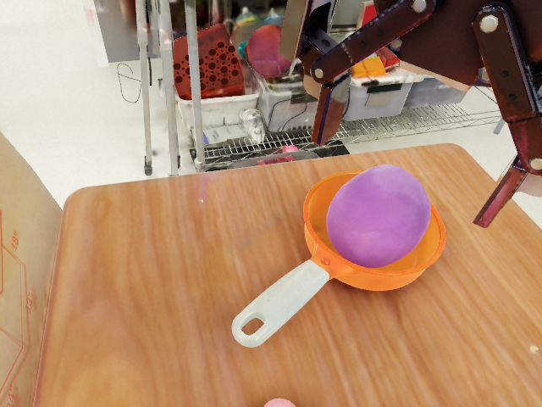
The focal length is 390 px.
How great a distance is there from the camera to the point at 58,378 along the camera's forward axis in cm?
19.8

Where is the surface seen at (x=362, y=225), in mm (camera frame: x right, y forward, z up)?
(52, 222, -12)

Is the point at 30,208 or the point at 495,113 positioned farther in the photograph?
the point at 495,113

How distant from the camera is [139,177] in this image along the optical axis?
1.417 metres

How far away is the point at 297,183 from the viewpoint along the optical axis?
1.031ft

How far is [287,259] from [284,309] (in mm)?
71

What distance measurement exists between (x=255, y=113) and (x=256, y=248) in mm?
1185

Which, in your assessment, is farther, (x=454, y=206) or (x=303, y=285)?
(x=454, y=206)

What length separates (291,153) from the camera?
46.28 inches

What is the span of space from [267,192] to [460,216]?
148mm

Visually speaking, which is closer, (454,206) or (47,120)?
(454,206)

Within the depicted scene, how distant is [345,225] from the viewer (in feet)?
0.747

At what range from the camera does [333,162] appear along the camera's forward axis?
1.102ft

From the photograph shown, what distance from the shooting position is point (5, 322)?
0.754ft

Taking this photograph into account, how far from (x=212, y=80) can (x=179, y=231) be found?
1.211 metres

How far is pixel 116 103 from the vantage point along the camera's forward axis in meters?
1.752

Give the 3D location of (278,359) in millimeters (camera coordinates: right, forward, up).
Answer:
(4, 213, -85)
